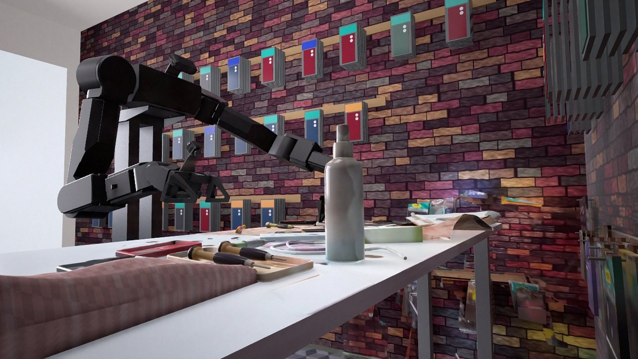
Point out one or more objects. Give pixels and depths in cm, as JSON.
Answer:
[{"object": "pink cloth", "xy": [60, 305], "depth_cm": 19.3}, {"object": "white cable", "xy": [278, 250], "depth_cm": 54.6}, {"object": "screwdriver", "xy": [243, 253], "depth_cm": 46.0}, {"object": "spray bottle", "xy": [342, 235], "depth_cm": 44.9}]

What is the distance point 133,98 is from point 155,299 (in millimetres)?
1072

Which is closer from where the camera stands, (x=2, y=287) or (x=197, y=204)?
(x=2, y=287)

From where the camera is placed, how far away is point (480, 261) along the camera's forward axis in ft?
3.721

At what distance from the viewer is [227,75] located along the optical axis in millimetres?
2576

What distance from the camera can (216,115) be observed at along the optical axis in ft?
4.681

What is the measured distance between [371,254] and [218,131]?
217.8 centimetres

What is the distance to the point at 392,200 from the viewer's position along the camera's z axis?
75.80 inches

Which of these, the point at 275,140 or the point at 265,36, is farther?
the point at 265,36

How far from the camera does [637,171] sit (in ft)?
2.288

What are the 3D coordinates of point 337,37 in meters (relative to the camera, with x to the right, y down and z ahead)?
(0.103, -0.809, 2.125)

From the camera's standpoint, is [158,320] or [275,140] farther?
[275,140]

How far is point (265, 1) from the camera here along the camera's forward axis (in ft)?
7.969

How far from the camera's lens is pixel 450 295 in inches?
69.17

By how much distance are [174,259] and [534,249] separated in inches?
62.92

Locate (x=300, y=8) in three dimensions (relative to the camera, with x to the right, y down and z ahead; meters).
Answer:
(-0.114, -1.045, 2.283)

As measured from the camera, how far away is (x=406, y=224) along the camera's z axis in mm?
1119

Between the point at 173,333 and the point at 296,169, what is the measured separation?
2033mm
